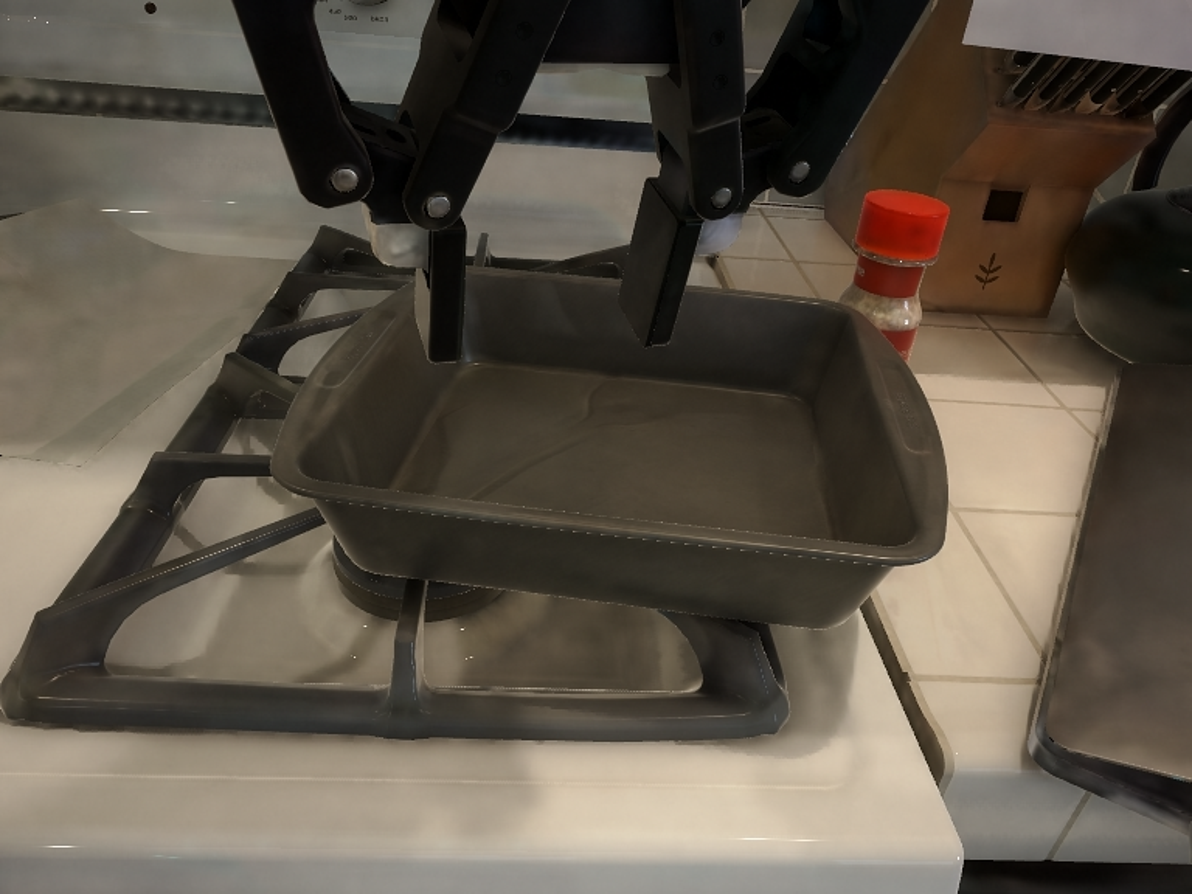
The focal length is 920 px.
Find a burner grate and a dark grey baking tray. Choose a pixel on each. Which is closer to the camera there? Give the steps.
Burner grate: at (736, 657), depth ~ 31.7 cm
Dark grey baking tray: at (792, 522), depth ~ 37.1 cm
Depths: 31.7 < 37.1
Answer: burner grate
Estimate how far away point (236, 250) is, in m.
0.695
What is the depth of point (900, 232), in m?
0.460
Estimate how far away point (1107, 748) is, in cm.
29.1
